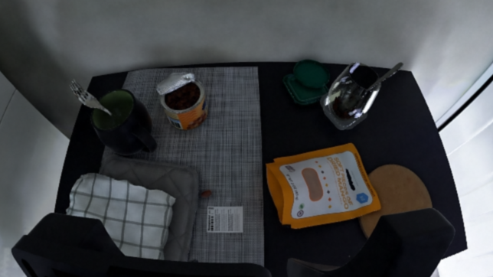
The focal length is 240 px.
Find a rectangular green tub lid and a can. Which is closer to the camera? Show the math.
Rectangular green tub lid: pixel (301, 91), depth ≈ 51.4 cm
Can: pixel (194, 120), depth ≈ 45.3 cm
Depths: 45.3 < 51.4
Closer to the camera: can
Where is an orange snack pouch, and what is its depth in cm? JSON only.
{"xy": [315, 198], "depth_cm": 37.3}
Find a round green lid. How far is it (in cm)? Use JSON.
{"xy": [308, 68], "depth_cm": 53.6}
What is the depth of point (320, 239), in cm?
38.0
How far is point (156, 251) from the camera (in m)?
0.333
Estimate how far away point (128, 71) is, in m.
0.554
